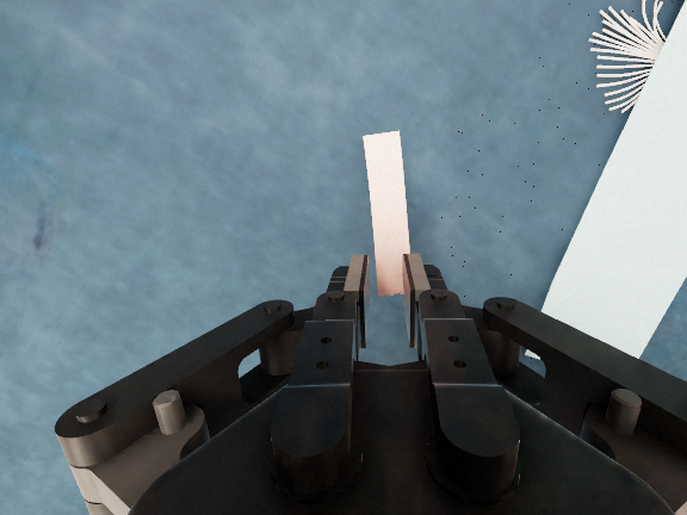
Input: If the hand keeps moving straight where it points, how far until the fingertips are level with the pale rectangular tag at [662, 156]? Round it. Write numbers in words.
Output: Six centimetres.
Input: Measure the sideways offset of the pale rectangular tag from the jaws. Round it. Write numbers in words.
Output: Right fourteen centimetres.
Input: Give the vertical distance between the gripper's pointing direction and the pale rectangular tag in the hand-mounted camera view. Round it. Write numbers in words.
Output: Up four centimetres.
